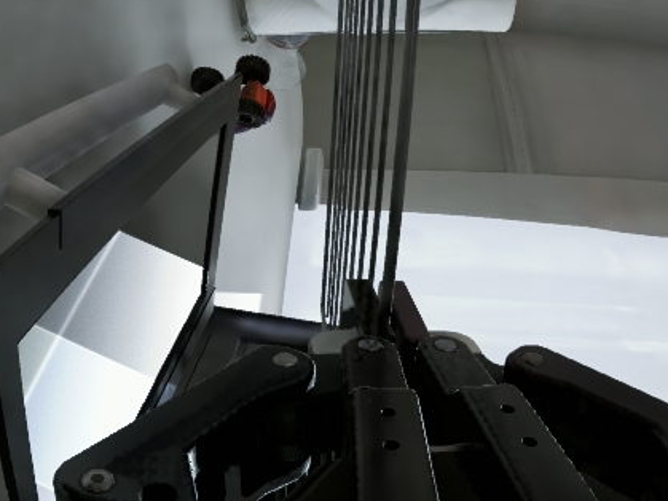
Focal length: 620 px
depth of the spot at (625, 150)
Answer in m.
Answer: 1.228 m
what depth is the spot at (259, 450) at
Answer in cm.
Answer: 12.7 cm
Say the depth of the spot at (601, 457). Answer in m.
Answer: 0.112 m
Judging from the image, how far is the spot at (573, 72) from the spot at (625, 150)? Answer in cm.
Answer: 27.0 cm
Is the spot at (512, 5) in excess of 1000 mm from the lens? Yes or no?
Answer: No
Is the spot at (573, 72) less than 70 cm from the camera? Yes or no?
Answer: No
